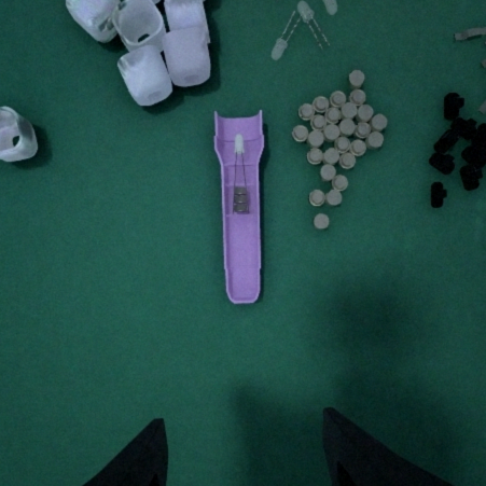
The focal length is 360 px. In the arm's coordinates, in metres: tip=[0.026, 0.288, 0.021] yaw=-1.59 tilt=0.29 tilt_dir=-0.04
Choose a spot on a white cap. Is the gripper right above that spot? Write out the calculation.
White cap: pixel (181, 68)
Spot straight below the gripper: (238, 363)
Gap right in the picture ≈ -0.016 m
Gap up in the picture ≈ 0.136 m
Picture right, in the arm's axes = (cos(yaw), sin(yaw)) = (cos(-1.59), sin(-1.59)) = (-0.019, -1.000)
Picture up, in the arm's axes = (-sin(yaw), cos(yaw)) = (1.000, -0.019)
Move = gap right * picture right + gap up * picture up = -0.016 * (-0.019, -1.000) + 0.136 * (1.000, -0.019) = (0.136, 0.013) m
Goal = tip + move = (0.026, 0.288) + (0.136, 0.013) = (0.162, 0.301) m
Length of the move = sqrt(0.136^2 + 0.013^2) = 0.137 m
Lined up (within 0.02 m)? 0.137 >= 0.02, so no
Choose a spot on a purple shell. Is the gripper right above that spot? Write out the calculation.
Purple shell: pixel (238, 199)
Spot straight below the gripper: (238, 363)
Gap right in the picture ≈ 0.005 m
Gap up in the picture ≈ 0.079 m
Picture right, in the arm's axes = (cos(yaw), sin(yaw)) = (cos(-1.59), sin(-1.59)) = (-0.019, -1.000)
Picture up, in the arm's axes = (-sin(yaw), cos(yaw)) = (1.000, -0.019)
Move = gap right * picture right + gap up * picture up = 0.005 * (-0.019, -1.000) + 0.079 * (1.000, -0.019) = (0.079, -0.007) m
Goal = tip + move = (0.026, 0.288) + (0.079, -0.007) = (0.105, 0.281) m
Length of the move = sqrt(0.079^2 + (-0.007)^2) = 0.079 m
Lined up (within 0.02 m)? 0.079 >= 0.02, so no
